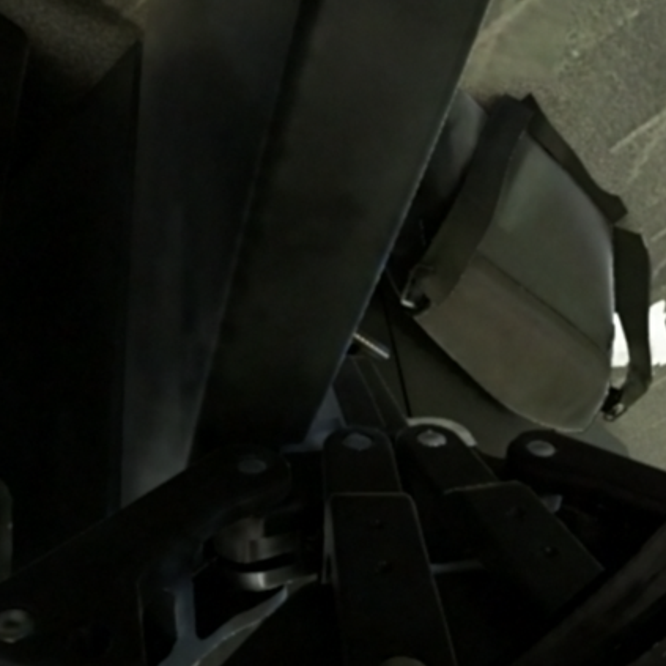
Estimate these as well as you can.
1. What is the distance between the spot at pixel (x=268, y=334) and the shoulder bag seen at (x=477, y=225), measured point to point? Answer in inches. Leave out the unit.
27
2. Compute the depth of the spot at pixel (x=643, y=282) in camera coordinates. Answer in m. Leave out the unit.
1.03
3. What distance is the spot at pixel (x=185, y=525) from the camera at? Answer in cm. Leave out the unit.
10
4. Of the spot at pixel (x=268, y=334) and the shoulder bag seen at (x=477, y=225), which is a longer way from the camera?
shoulder bag seen at (x=477, y=225)
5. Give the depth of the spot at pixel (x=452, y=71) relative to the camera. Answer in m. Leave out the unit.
0.08
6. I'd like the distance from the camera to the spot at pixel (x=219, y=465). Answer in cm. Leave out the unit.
12
